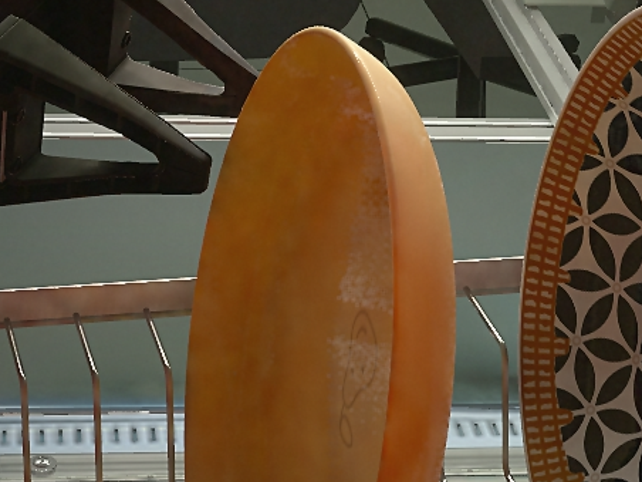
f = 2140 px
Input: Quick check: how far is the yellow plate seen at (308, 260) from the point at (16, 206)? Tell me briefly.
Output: Around 87.9 cm.
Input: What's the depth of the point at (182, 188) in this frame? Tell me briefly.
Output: It's about 68.5 cm away.
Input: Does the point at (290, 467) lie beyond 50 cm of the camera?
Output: yes
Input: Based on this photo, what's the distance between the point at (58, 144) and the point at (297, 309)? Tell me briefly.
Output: It's about 97.4 cm.
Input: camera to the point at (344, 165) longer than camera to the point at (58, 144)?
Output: no
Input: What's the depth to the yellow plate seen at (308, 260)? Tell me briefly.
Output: The camera is 68.6 cm from the yellow plate seen at (308, 260).
